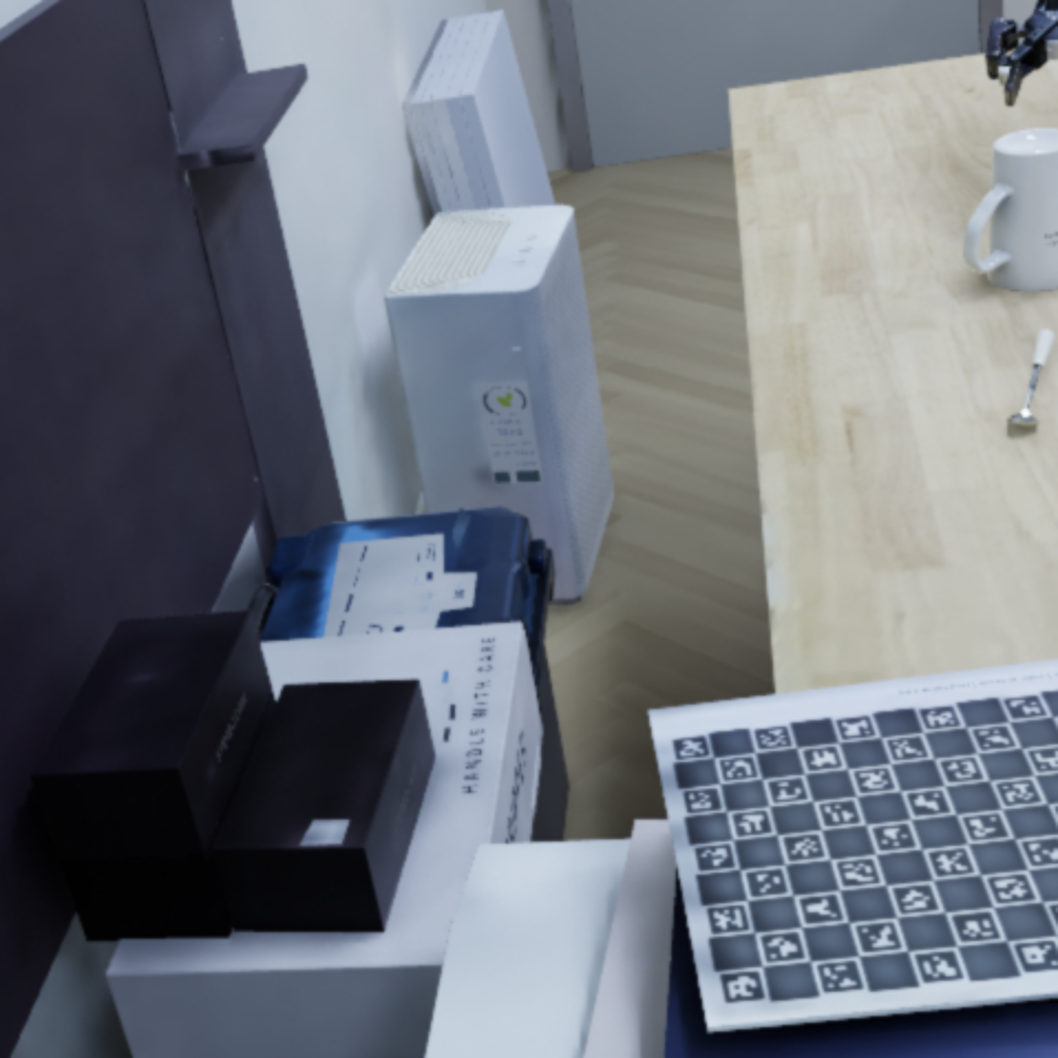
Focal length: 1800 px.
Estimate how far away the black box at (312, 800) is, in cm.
130.0
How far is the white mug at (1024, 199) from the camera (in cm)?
159.9
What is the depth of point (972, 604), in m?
1.20
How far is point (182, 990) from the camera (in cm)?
124.0
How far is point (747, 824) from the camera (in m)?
0.84
